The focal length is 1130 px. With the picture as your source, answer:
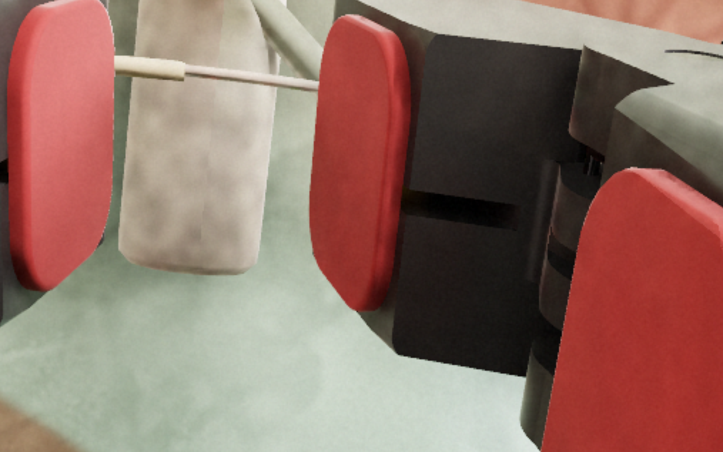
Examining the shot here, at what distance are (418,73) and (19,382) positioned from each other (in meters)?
0.123

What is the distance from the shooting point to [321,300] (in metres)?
0.218

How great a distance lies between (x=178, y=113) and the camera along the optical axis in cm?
18.6

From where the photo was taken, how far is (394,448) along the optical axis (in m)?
0.224

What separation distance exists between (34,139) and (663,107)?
7.2 centimetres

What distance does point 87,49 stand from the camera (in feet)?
0.461

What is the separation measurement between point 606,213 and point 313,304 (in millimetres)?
138

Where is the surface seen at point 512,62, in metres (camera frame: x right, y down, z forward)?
(0.016, -0.017, 0.123)

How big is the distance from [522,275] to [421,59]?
0.027 meters

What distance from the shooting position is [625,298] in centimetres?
8.0

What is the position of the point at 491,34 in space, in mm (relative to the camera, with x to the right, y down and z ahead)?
(14, -21, 126)

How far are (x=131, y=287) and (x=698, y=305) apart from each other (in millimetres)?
158

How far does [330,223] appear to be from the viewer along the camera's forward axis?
0.149 metres

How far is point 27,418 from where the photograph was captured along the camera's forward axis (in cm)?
21.6

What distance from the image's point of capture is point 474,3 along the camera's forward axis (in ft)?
0.502

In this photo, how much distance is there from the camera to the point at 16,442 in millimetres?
216

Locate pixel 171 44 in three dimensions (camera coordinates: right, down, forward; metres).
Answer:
(-0.031, -0.029, 0.185)
